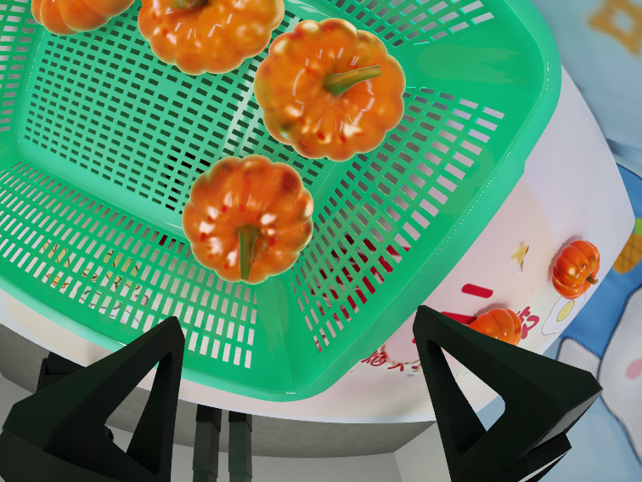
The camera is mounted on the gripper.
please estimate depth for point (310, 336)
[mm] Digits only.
179
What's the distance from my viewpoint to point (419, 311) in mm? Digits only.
112
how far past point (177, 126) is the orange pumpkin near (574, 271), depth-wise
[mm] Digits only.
95
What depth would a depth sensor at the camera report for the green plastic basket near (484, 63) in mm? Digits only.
114
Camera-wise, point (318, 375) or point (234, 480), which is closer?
point (318, 375)
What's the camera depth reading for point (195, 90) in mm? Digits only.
160
